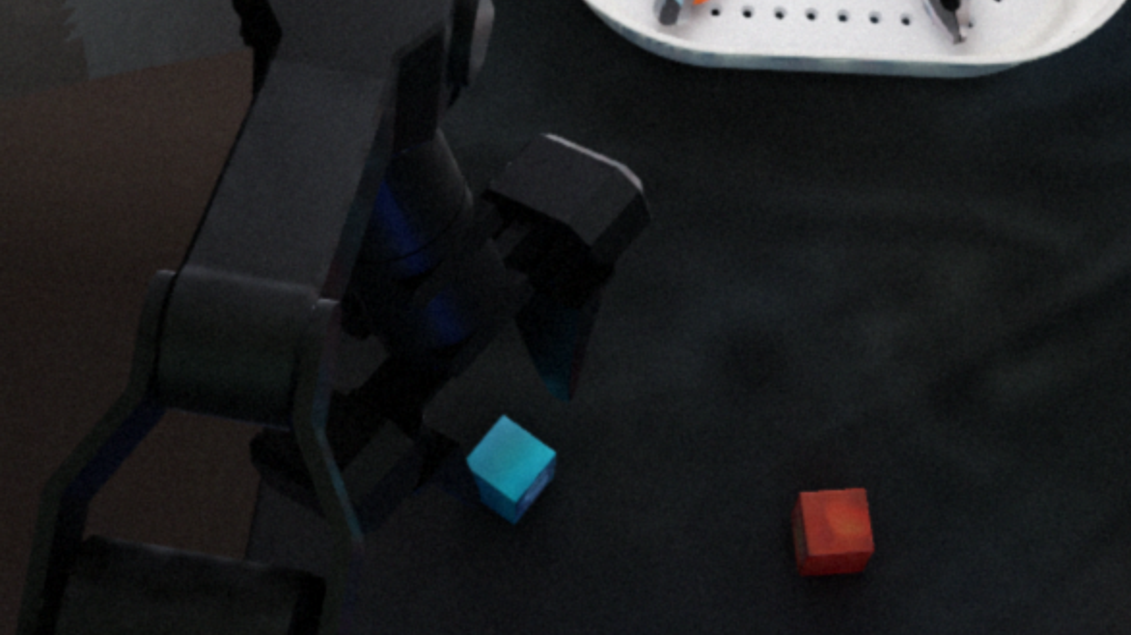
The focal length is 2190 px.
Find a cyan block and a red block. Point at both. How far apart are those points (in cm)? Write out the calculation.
Cyan block: at (512, 464), depth: about 96.5 cm
Red block: at (823, 537), depth: about 97.3 cm
Offset across the image: about 14.1 cm
Depth offset = 97.3 - 96.5 = 0.8 cm
Total distance = sqrt(offset across the image^2 + depth offset^2) = sqrt(14.1^2 + 0.8^2) = 14.1 cm
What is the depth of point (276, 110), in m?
0.66
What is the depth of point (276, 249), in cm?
60.8
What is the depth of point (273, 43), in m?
0.69
